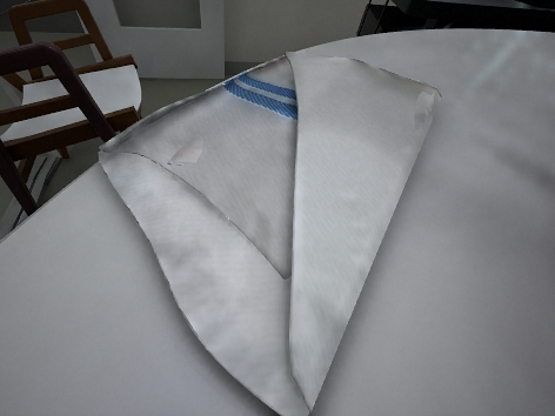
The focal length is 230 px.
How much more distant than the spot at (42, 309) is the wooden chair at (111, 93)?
676 millimeters
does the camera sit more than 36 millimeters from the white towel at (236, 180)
yes
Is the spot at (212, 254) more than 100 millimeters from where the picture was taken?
no
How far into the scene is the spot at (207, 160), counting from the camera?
87 millimeters
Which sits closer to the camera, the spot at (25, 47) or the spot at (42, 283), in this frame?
the spot at (42, 283)
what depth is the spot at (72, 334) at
49 millimeters
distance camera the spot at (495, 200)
113 millimeters
